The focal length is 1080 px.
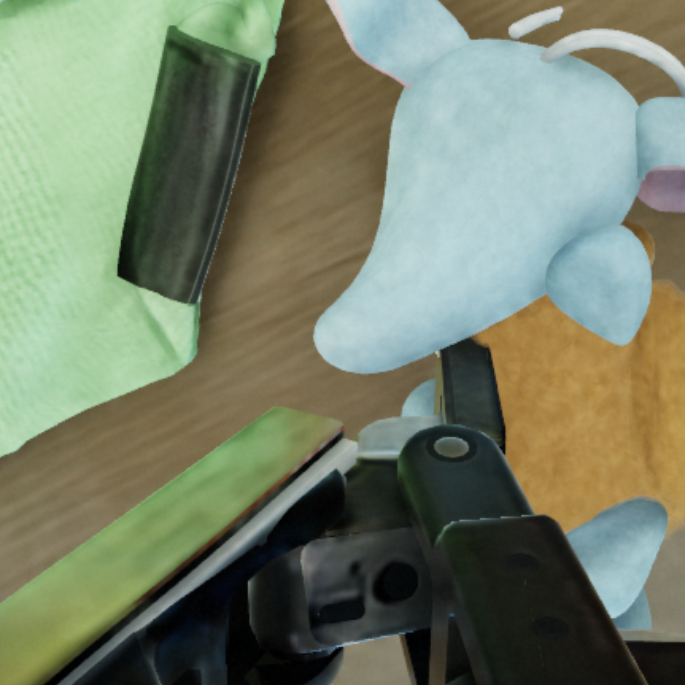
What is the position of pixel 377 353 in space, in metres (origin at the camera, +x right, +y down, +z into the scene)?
(0.005, 0.001, 0.138)

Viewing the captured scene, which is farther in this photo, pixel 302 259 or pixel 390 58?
pixel 302 259

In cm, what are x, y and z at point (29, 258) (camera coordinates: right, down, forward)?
(-6.0, -1.6, 20.9)

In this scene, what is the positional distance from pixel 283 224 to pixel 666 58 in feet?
0.304

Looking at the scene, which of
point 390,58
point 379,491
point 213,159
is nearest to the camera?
point 379,491

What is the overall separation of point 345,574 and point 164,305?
0.333 feet

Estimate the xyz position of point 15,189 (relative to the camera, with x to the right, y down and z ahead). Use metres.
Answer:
(-0.061, -0.029, 0.205)

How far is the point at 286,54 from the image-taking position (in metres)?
0.197

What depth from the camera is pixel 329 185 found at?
0.207 meters

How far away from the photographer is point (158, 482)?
0.234 meters

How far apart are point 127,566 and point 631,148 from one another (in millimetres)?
82

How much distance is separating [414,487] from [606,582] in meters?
0.038

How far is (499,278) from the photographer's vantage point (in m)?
0.139

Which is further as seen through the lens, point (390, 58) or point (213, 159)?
point (213, 159)

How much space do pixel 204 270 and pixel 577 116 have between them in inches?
3.59

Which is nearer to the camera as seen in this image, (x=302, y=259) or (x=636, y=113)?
(x=636, y=113)

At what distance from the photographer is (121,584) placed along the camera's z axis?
0.309 feet

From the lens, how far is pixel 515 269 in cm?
13.9

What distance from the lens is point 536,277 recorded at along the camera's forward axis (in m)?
0.141

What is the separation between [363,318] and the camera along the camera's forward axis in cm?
13.6

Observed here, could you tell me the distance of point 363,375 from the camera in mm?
223

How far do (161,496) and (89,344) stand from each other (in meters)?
0.116

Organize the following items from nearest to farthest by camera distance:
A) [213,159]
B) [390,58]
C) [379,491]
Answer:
[379,491] → [390,58] → [213,159]
